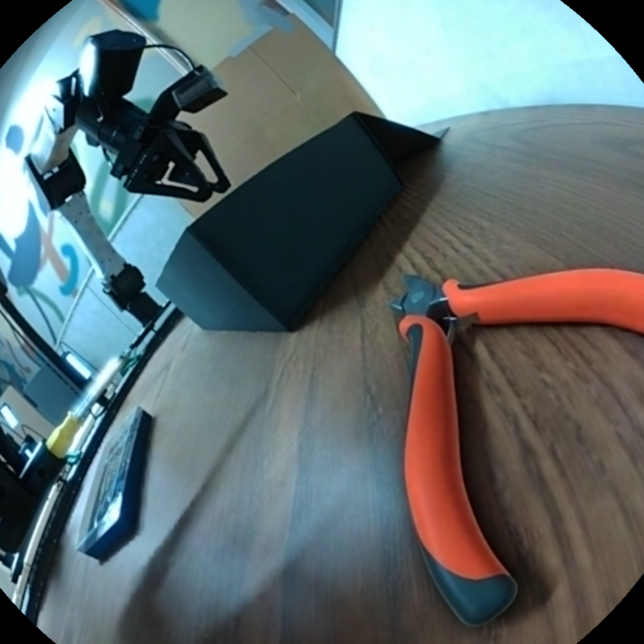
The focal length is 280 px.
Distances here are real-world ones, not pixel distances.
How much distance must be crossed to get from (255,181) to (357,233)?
8.2 cm

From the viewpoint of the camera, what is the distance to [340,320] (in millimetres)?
133

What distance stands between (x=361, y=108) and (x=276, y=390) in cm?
101.0

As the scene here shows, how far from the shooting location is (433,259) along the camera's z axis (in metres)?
0.120

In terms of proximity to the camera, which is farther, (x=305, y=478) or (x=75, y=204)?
(x=75, y=204)

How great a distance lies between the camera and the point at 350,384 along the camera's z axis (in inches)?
3.83

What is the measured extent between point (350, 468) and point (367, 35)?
2.528 ft

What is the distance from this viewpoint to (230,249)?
0.458 feet

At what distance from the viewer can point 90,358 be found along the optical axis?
1.432 metres

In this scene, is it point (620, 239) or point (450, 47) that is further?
point (450, 47)

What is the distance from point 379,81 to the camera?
1.901ft

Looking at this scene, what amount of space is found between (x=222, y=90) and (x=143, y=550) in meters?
0.344

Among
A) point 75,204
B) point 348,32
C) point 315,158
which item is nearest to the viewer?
point 315,158

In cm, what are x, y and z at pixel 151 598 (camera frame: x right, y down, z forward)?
(-7.2, 11.7, 6.1)

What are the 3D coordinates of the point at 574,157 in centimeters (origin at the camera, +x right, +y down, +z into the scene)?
(14.6, -9.5, 9.5)

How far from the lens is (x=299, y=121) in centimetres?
79.6

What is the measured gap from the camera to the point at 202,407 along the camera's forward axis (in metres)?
0.162
